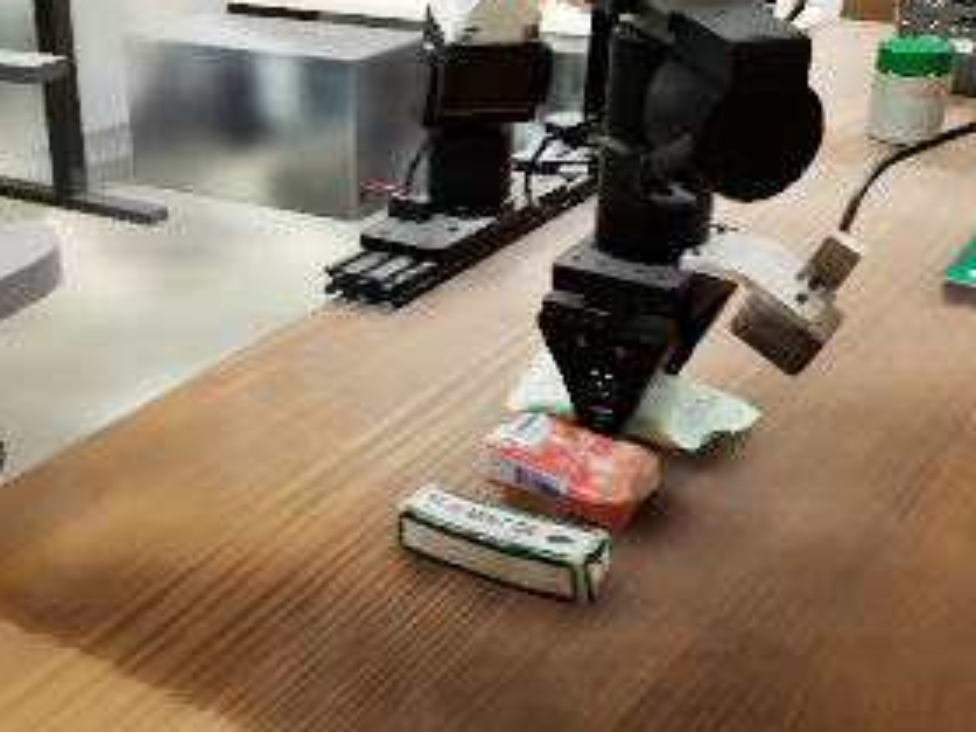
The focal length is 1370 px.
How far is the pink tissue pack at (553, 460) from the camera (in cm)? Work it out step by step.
Physical span: about 8.2 cm
Edges: (486, 435), (646, 495)
Span in pixels = sqrt((646 - 486)^2 + (495 - 435)^2) = 171 px
Distance from the camera = focal length * physical span / span in pixels = 1370 * 8.2 / 171 = 65.7 cm
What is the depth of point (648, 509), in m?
0.667
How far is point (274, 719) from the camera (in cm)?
52.7
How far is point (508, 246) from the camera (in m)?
1.022
